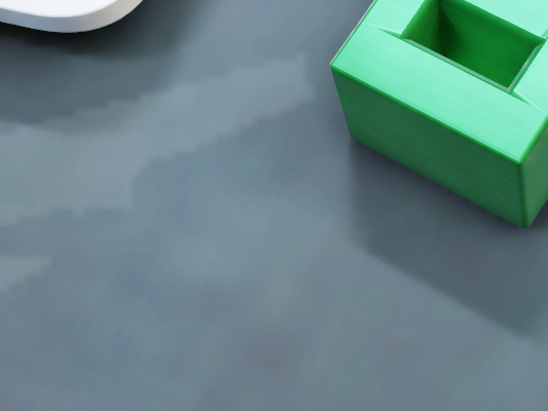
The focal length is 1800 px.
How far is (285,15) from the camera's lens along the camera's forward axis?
1.531ft

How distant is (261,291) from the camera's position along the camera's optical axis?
436mm

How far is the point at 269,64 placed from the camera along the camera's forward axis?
1.514 ft

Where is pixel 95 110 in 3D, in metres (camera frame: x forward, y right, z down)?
(0.465, -0.046, -0.024)

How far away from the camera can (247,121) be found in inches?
17.95

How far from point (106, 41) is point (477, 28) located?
10.6 cm

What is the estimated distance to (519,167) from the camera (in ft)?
1.311

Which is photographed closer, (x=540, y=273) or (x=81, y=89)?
(x=540, y=273)

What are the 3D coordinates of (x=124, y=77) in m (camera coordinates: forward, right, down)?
(0.467, -0.039, -0.033)

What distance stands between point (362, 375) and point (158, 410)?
4.9 centimetres

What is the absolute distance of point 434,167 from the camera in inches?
16.93

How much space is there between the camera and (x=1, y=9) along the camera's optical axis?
17.75 inches

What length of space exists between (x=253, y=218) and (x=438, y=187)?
0.151ft

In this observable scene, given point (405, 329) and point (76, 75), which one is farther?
point (76, 75)

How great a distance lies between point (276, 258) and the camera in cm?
43.9

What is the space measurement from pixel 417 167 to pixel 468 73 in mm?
37

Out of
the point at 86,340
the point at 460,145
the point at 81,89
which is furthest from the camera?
the point at 81,89

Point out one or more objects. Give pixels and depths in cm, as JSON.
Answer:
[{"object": "holder", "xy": [513, 70], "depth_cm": 42.8}]
